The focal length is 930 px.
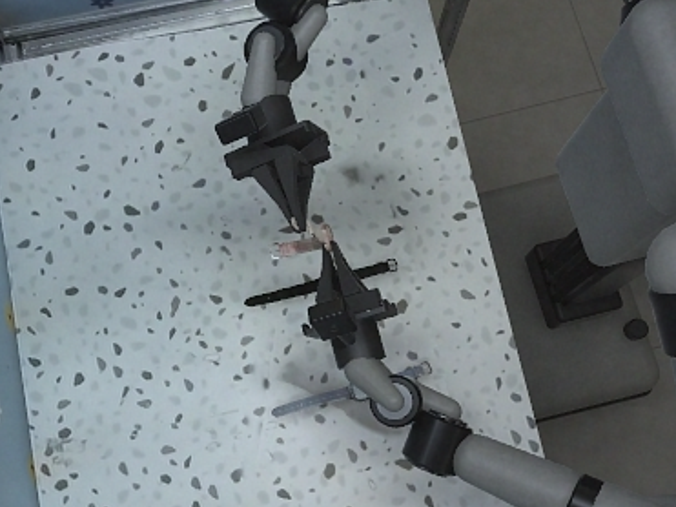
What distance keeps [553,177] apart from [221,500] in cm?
106.5

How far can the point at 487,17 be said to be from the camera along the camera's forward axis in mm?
2266

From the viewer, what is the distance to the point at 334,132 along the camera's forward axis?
4.530 ft

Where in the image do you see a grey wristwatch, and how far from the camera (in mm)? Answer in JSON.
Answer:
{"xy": [341, 393], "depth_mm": 1274}

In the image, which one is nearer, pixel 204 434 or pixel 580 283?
pixel 204 434

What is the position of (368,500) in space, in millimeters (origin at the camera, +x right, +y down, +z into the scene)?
(41, 331, 1247)

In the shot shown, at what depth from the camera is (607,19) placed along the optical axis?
89.67 inches

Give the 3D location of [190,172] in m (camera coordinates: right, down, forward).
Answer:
(-0.217, -0.119, 1.355)

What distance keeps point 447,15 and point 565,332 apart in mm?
657

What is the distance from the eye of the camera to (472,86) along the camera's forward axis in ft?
7.280

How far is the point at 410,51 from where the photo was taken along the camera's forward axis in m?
1.419

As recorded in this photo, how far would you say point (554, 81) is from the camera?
2.231 meters

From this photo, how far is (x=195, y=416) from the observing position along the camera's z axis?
1264 mm

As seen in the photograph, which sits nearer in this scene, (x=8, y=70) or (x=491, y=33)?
(x=8, y=70)

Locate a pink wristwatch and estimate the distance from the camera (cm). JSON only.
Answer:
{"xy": [319, 230], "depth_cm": 106.4}

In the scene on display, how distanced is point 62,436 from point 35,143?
0.438 m

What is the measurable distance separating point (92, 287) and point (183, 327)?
14.5 centimetres

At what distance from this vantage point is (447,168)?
4.508ft

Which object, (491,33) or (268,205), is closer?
(268,205)
